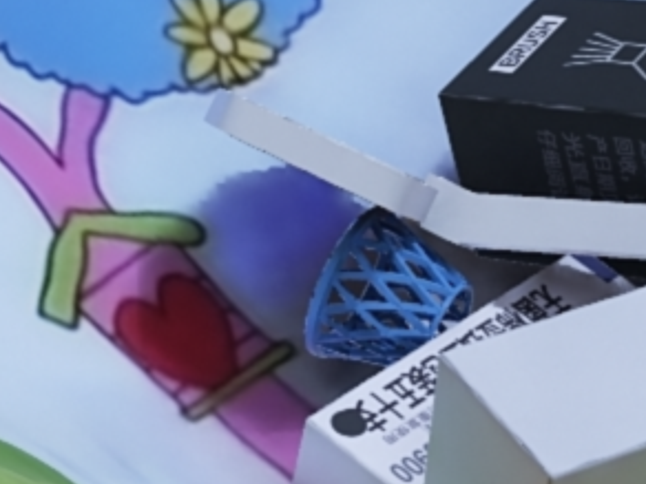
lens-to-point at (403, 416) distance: 27.5 inches
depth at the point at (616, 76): 29.1 inches
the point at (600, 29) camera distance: 29.7 inches
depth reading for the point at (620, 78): 29.0 inches
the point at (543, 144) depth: 29.2 inches
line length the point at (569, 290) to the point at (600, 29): 2.1 inches
